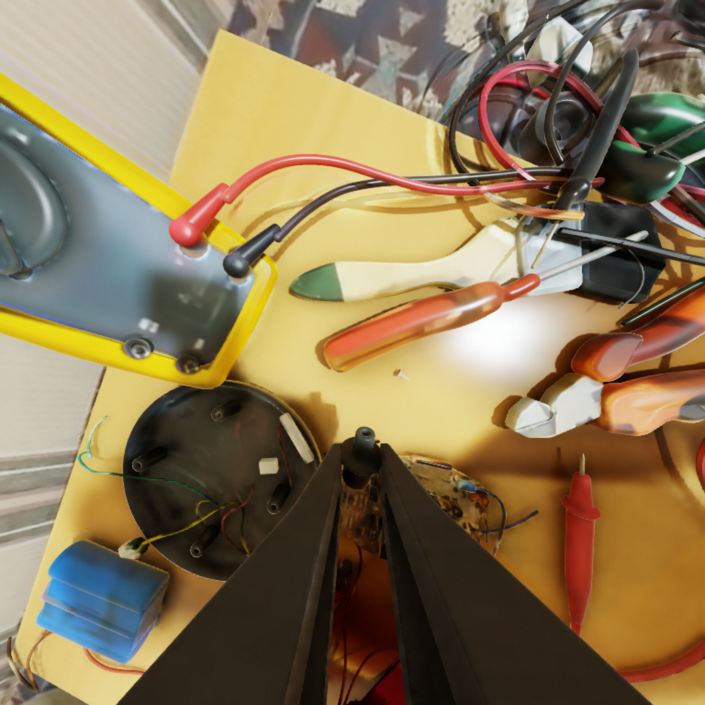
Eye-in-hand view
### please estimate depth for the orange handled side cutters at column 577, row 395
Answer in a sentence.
Along the camera's viewing axis, the orange handled side cutters at column 577, row 395 is 106 millimeters out.

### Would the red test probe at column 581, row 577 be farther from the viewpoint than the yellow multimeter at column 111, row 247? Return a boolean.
true

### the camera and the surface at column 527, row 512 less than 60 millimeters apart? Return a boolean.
false

